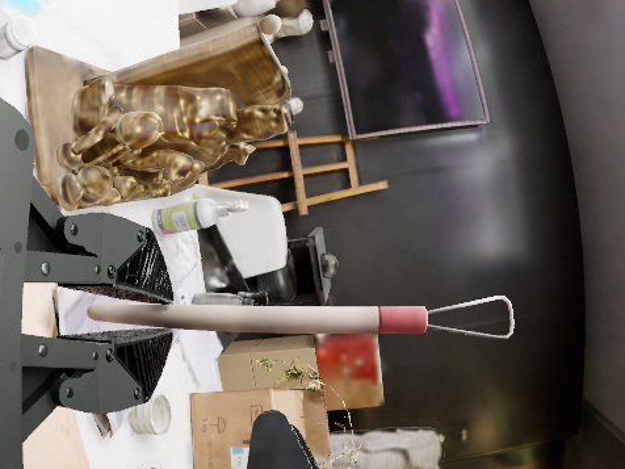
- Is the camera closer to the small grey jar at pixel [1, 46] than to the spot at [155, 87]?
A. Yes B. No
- A
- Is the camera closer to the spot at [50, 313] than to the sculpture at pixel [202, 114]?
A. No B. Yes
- B
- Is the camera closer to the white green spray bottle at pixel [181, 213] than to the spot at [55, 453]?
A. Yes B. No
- B
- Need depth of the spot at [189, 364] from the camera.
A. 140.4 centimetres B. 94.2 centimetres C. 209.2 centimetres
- B
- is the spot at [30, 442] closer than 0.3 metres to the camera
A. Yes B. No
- B
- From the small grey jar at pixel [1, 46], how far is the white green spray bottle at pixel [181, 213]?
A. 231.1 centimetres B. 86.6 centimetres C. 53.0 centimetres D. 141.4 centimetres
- C
